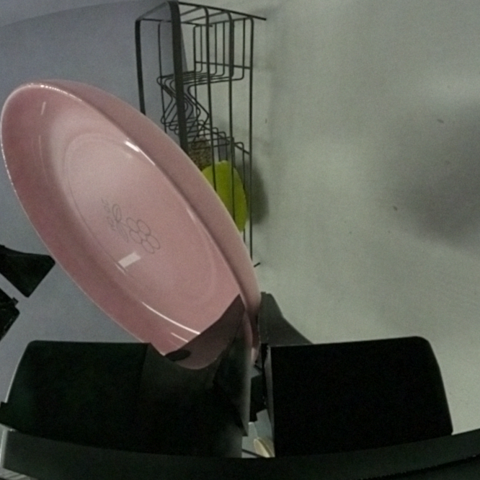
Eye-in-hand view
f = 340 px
<question>Tool tip moves 38 cm along its heading. Still short of the dark wire dish rack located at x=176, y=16 afterwards? True or false?</question>
<answer>False.</answer>
<question>Tell me whether the dark wire dish rack is left or right of the end effector.</question>
<answer>left</answer>
